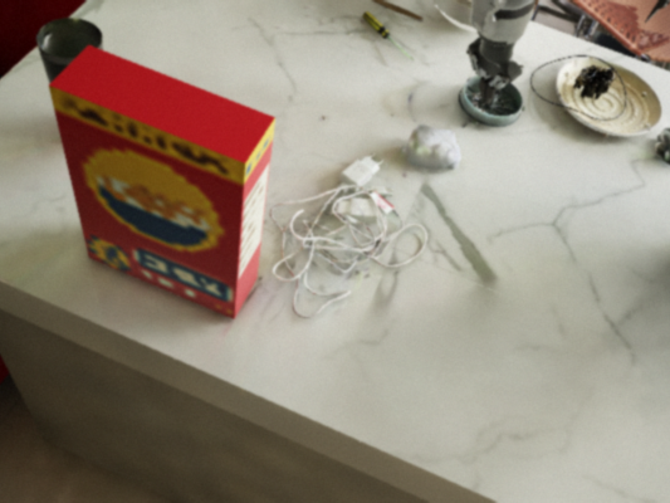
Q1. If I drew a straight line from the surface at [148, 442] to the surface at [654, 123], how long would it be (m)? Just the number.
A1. 1.118

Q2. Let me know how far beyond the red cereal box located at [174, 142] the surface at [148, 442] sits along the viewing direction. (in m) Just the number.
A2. 0.692

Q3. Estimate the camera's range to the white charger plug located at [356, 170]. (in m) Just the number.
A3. 1.081

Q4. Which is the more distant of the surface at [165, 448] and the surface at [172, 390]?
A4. surface at [165, 448]

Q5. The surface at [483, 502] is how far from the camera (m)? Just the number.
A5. 0.851

